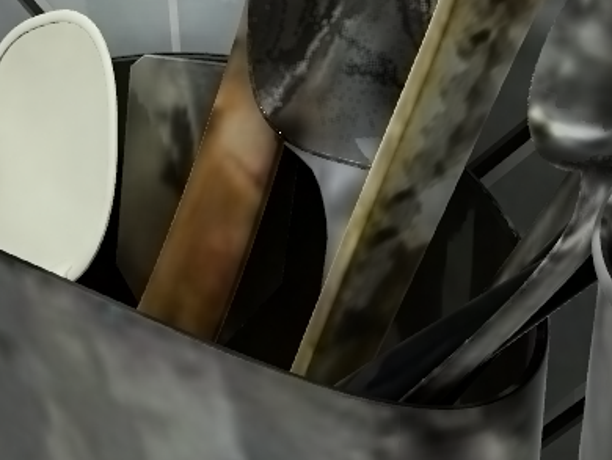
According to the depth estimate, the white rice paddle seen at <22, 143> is 33.1 inches from the camera.
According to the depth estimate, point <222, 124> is 32.2 inches from the camera.
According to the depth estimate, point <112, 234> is 34.7 inches from the camera.
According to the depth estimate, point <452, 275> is 31.7 inches from the camera.
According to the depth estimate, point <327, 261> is 31.6 inches from the camera.
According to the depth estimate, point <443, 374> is 28.6 inches from the camera.
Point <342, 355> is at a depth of 30.7 inches.
